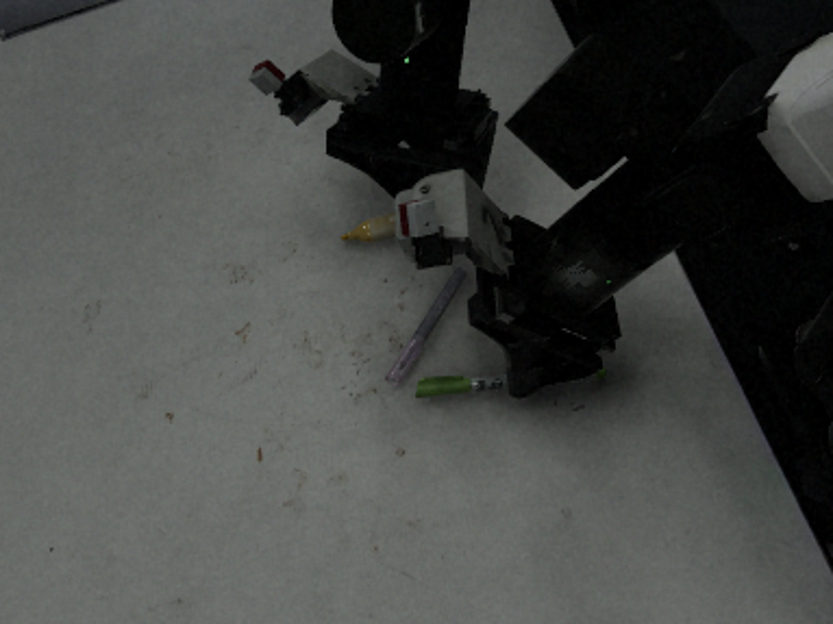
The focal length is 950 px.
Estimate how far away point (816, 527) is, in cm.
59.1
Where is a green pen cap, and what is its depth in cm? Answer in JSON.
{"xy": [449, 383], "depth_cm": 71.1}
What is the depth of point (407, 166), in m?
0.687
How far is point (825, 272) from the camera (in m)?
0.688
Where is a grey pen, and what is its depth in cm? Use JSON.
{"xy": [462, 272], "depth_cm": 77.2}
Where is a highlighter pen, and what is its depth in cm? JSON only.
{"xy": [388, 225], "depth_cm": 82.0}
